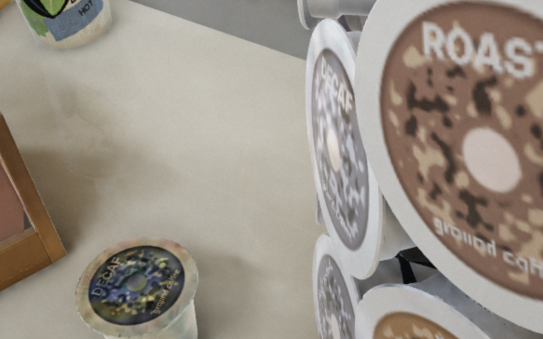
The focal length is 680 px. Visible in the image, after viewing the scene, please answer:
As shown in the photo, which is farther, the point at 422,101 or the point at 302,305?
the point at 302,305

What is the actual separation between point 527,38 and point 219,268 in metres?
0.281

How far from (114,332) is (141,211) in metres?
0.115

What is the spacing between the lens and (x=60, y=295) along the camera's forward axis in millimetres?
338

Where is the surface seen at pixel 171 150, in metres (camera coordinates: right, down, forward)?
(-0.060, -0.011, 0.408)

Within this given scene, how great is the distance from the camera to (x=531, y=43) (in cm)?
7.3

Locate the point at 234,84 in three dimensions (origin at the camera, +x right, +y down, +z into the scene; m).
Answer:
(-0.025, -0.056, 0.450)

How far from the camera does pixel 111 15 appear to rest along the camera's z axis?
52.8 cm

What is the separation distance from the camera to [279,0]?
44.2cm

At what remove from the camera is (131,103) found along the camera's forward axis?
445mm

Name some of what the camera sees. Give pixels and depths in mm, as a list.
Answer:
- coffee pod [131, 314]: 272 mm

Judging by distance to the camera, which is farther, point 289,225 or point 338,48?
point 289,225

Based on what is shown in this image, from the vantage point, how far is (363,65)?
0.320 feet

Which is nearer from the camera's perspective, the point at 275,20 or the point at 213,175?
the point at 213,175

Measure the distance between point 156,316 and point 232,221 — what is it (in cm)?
10.1

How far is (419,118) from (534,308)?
2.9cm

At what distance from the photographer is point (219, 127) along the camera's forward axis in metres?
0.420

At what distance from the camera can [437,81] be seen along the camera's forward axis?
0.283 feet
